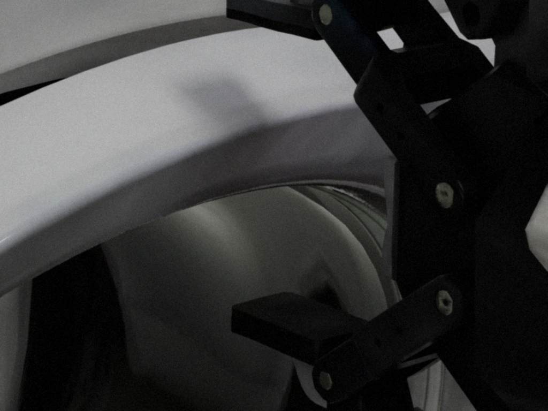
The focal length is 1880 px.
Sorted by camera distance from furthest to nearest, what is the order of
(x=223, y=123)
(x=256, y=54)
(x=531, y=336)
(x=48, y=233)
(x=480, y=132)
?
(x=256, y=54) > (x=223, y=123) > (x=48, y=233) > (x=480, y=132) > (x=531, y=336)

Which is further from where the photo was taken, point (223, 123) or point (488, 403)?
point (223, 123)

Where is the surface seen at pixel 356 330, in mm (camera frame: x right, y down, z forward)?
(20, 30, 452)

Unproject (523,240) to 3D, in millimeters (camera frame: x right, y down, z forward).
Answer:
(50, 7, 378)

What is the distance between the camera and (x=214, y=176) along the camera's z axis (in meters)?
0.505

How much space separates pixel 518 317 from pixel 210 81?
0.519 ft

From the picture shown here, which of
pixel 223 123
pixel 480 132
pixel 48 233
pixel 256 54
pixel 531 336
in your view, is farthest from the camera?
pixel 256 54

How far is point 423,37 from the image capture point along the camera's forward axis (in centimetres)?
45.3

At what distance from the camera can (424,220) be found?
435 millimetres

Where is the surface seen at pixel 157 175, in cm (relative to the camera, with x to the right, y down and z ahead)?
(-3.0, -0.8, 48.3)

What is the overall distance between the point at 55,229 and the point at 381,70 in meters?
0.094

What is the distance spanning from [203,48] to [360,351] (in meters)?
0.114

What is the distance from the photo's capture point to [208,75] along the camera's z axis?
0.514 meters

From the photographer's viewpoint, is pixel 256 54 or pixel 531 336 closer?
pixel 531 336

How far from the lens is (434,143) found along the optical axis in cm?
41.9

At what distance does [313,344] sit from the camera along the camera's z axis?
0.477 m

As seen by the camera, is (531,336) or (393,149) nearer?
(531,336)

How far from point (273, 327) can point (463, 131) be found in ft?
0.308

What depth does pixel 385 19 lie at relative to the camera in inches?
17.75

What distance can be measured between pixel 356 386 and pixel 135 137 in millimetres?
87

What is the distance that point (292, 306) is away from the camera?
0.503 meters

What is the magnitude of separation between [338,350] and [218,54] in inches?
4.04

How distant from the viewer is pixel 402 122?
42.4 centimetres
